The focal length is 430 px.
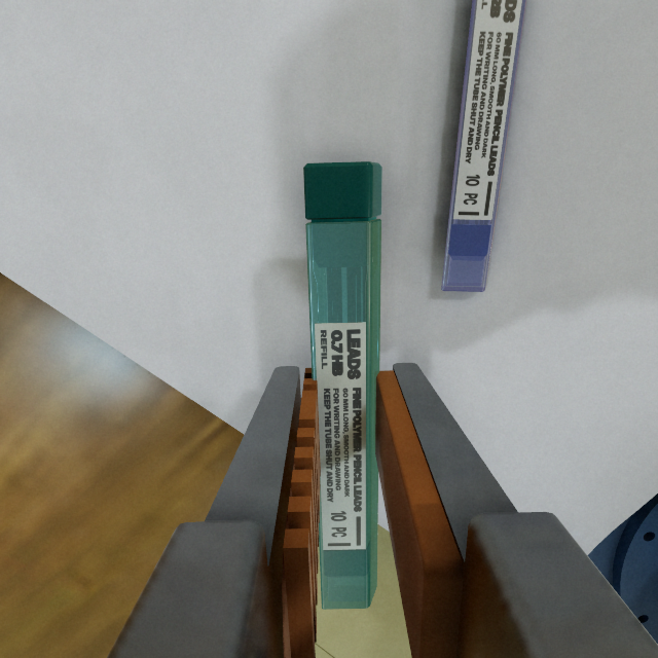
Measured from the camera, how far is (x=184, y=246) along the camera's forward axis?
0.09m

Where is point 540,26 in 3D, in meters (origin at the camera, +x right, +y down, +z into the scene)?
(0.037, -0.053, 0.076)

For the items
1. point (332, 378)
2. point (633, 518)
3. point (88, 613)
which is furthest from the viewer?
point (633, 518)

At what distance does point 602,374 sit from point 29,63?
0.13 metres

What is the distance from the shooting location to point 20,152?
82mm

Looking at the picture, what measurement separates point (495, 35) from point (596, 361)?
0.227ft

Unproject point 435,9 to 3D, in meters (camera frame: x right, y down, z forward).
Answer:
(0.019, -0.056, 0.075)

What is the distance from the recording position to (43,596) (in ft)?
0.39

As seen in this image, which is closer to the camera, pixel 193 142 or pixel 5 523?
pixel 193 142

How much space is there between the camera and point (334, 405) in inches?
2.56

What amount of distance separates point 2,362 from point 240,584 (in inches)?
3.93

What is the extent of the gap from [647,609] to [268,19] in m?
0.48

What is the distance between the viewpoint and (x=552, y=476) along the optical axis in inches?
4.14

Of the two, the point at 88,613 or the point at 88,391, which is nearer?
the point at 88,391

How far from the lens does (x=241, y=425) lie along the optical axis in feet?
0.33

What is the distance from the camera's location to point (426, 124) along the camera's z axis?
0.08 m

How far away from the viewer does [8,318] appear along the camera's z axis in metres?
0.10
